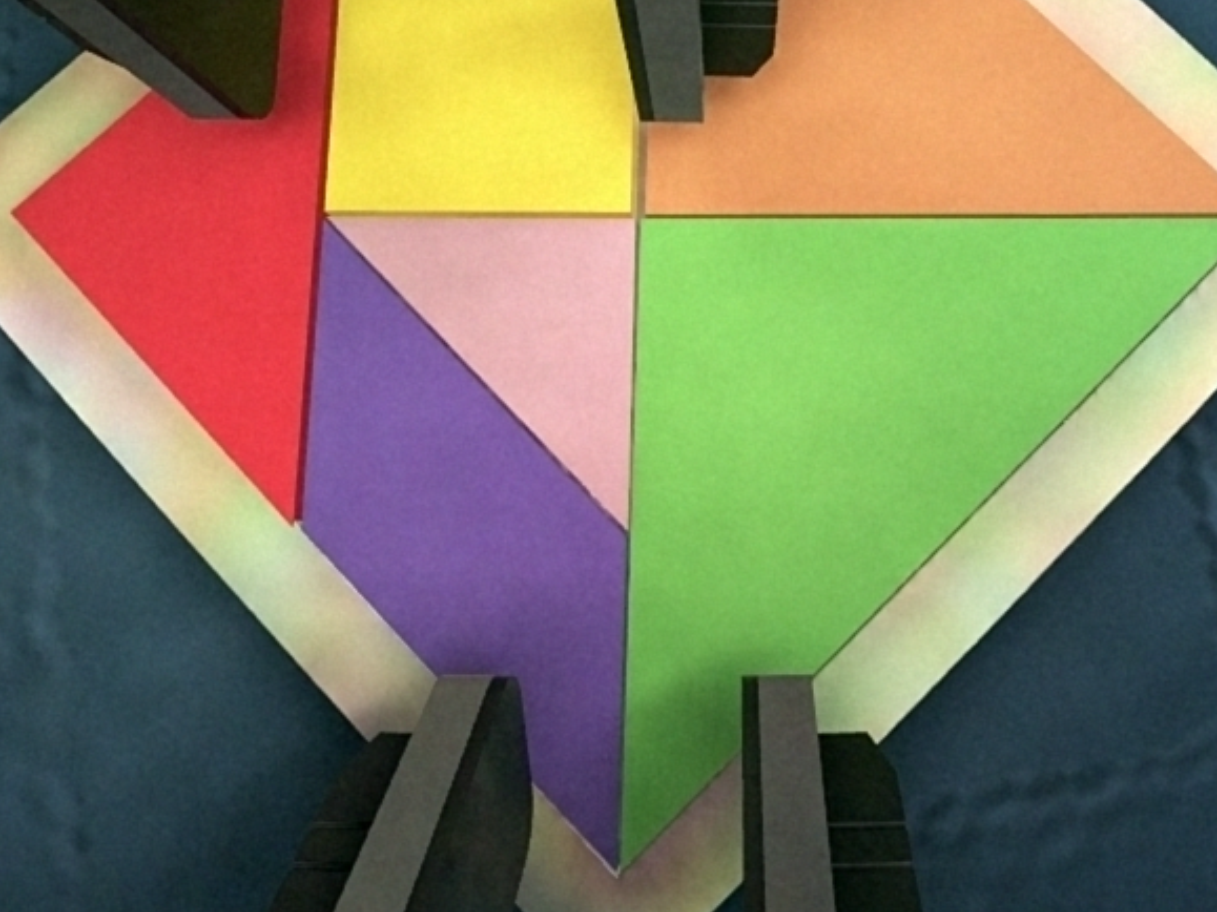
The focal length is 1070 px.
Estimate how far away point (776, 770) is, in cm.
9.0
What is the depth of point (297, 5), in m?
0.126
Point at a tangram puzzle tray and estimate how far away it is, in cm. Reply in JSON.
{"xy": [881, 675], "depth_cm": 11.5}
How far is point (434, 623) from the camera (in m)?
0.115
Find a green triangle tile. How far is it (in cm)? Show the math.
Position in the image: (814, 356)
Edges: (639, 251), (939, 545)
Size in the image = sqrt((939 - 639)^2 + (545 - 251)^2) = 420 px
True size ≈ 4.7 cm
Distance = focal length * true size / size in the image = 1070 * 4.7 / 420 = 12.0 cm
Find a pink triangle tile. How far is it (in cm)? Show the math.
Position in the image: (576, 339)
Edges: (477, 375), (637, 222)
Size in the image = sqrt((637 - 477)^2 + (375 - 222)^2) = 221 px
True size ≈ 2.5 cm
Distance = focal length * true size / size in the image = 1070 * 2.5 / 221 = 12.1 cm
